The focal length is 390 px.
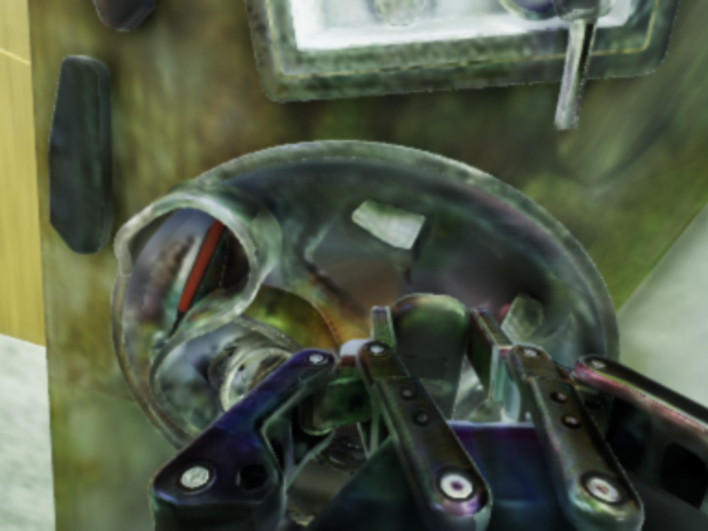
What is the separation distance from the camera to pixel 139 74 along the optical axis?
0.191 m

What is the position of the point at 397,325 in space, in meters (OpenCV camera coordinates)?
(0.018, 0.025, 0.159)

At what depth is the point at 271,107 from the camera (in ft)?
0.636

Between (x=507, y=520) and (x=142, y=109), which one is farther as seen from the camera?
(x=142, y=109)

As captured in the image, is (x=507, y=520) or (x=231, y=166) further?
(x=231, y=166)

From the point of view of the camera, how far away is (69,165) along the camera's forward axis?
20.2 centimetres

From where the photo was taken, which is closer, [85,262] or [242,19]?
[242,19]

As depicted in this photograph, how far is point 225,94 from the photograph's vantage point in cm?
19.3

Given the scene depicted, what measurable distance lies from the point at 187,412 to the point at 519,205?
22.3 centimetres

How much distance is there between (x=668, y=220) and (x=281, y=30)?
218 millimetres

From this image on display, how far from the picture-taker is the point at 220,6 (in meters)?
0.175

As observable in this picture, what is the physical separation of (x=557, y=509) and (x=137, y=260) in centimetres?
20.2

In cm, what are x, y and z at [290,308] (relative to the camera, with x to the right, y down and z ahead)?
(-3.6, 2.5, 22.2)

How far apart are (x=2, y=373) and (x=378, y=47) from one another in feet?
5.849

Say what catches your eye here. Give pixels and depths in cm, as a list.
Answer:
- white green flat chip [378,220]: 20.0 cm

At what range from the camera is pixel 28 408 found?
1462 mm

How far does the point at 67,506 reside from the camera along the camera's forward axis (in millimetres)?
378

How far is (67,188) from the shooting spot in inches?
8.21
